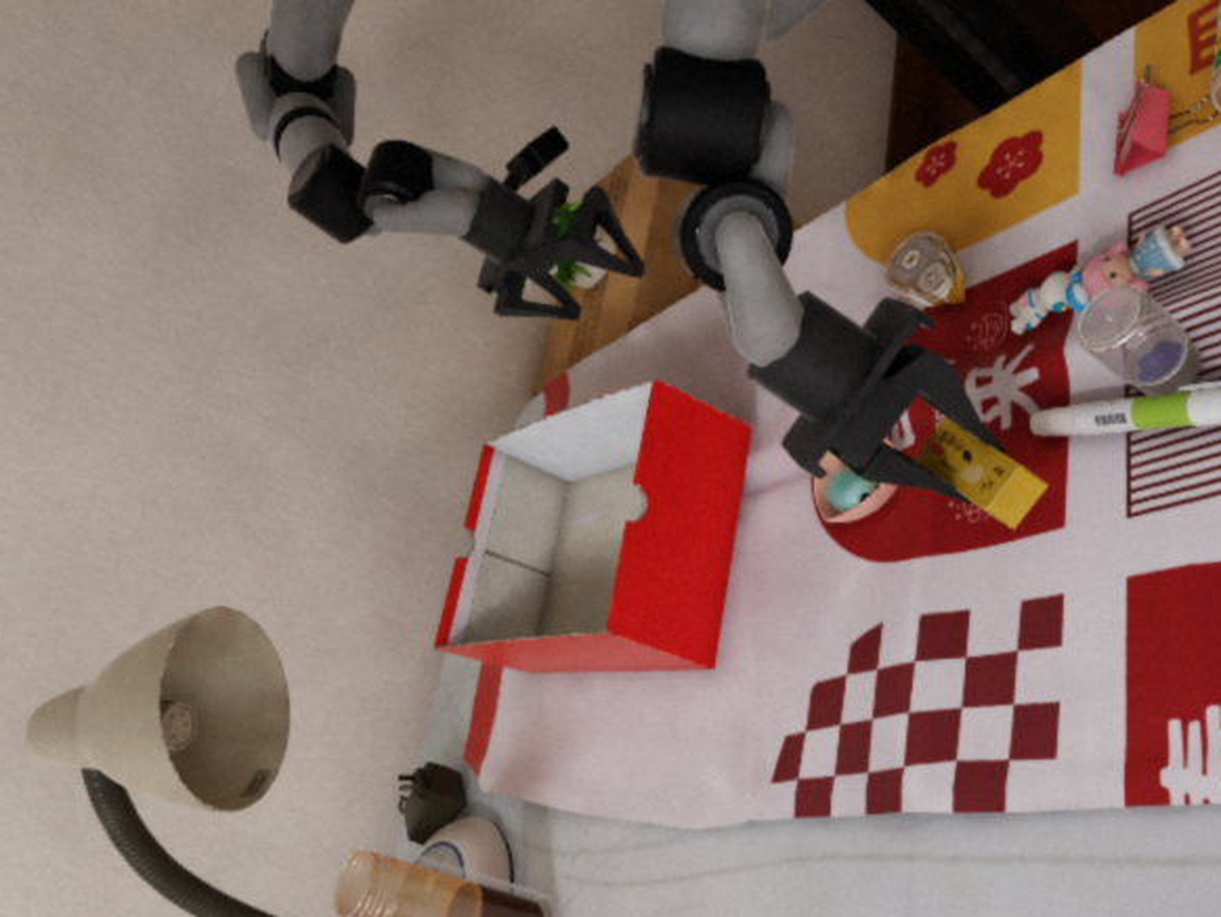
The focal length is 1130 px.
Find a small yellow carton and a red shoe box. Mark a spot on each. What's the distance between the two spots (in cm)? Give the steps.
Small yellow carton: at (995, 494), depth ≈ 60.6 cm
Red shoe box: at (655, 607), depth ≈ 81.9 cm
Gap across the image ≈ 19.0 cm
Depth gap = 81.9 - 60.6 = 21.3 cm
Total distance = √(gap across the image² + depth gap²) = √(19.0² + 21.3²) = 28.5 cm
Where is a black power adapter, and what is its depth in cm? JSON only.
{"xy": [426, 811], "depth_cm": 103.8}
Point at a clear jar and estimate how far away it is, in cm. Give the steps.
Location: (1161, 347)
Edges: (1093, 299), (1174, 375)
Span in pixels = √((1174 - 1093)² + (375 - 299)²) = 111 px
Actual span ≈ 5.9 cm
Distance = focal length × actual span / span in pixels = 1130 × 5.9 / 111 = 60.1 cm
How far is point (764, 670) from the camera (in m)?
0.80
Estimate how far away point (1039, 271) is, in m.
0.75
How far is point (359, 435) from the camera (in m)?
1.29
